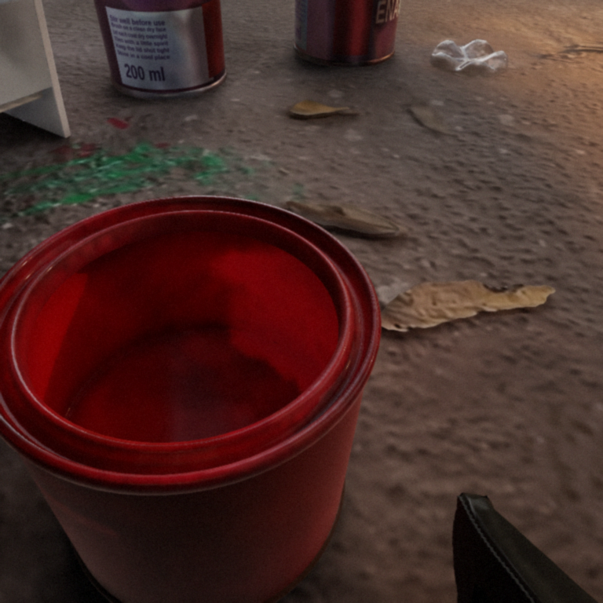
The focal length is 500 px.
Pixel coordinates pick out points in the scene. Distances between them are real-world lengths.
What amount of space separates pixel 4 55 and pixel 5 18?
0.053ft

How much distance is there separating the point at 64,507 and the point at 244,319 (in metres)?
0.080

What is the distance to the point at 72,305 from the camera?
12.9 centimetres

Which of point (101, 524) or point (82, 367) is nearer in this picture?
point (101, 524)

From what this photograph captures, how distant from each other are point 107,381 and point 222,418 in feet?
0.118

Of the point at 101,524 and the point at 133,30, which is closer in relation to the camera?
the point at 101,524

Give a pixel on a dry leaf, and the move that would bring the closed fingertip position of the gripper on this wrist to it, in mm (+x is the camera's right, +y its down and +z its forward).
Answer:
[473, 299], offset (87, -41, 110)

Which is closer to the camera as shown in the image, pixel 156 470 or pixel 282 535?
pixel 156 470

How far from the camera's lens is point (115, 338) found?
0.148 m

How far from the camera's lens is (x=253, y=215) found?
13.2 cm

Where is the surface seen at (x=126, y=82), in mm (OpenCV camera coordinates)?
(-116, -145, 332)

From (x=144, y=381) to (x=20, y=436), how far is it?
0.217ft

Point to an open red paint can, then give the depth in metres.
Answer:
(126, 349), 0.153 metres

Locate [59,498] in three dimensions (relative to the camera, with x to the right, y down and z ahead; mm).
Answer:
(-43, 35, 89)

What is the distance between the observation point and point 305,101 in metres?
0.332

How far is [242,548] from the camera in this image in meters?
0.098

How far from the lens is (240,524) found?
0.298 feet

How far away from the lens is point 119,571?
0.105 metres

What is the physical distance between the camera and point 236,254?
143 mm
